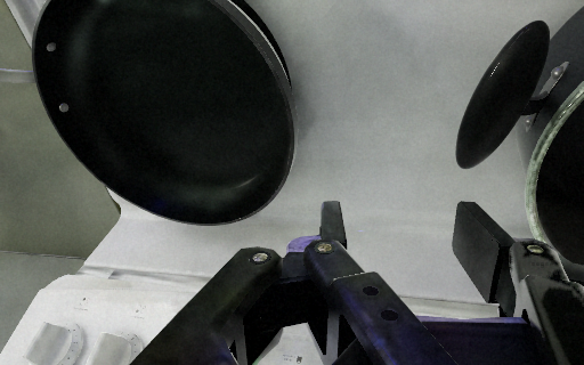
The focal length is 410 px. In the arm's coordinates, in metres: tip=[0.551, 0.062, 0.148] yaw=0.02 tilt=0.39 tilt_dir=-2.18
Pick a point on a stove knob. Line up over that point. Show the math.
Stove knob: at (62, 342)
Where the gripper would land: (416, 35)
Gap right in the picture ≈ -0.287 m
Gap up in the picture ≈ -0.250 m
Picture right, in the arm's axes = (cos(yaw), sin(yaw)) = (cos(0.02), sin(0.02)) = (1.000, 0.020)
Picture up, in the arm's axes = (-sin(yaw), cos(yaw)) = (-0.020, 1.000)
Move = gap right × picture right + gap up × picture up = -0.287 × (1.000, 0.020) + (-0.250) × (-0.020, 1.000) = (-0.282, -0.256) m
New position = tip + move = (0.551, 0.062) + (-0.282, -0.256) = (0.269, -0.194) m
Length of the move = √((-0.282)² + (-0.256)²) = 0.381 m
Lined up to begin with (within 0.02 m)? 0.381 ≥ 0.02, so no
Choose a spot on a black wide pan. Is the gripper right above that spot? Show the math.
Black wide pan: at (153, 108)
Where the gripper would land: (416, 35)
Gap right in the picture ≈ -0.260 m
Gap up in the picture ≈ -0.092 m
Picture right, in the arm's axes = (cos(yaw), sin(yaw)) = (cos(0.02), sin(0.02)) = (1.000, 0.020)
Picture up, in the arm's axes = (-sin(yaw), cos(yaw)) = (-0.020, 1.000)
Move = gap right × picture right + gap up × picture up = -0.260 × (1.000, 0.020) + (-0.092) × (-0.020, 1.000) = (-0.258, -0.097) m
New position = tip + move = (0.551, 0.062) + (-0.258, -0.097) = (0.293, -0.035) m
Length of the move = √((-0.258)² + (-0.097)²) = 0.276 m
Lined up (within 0.02 m)? 0.276 ≥ 0.02, so no
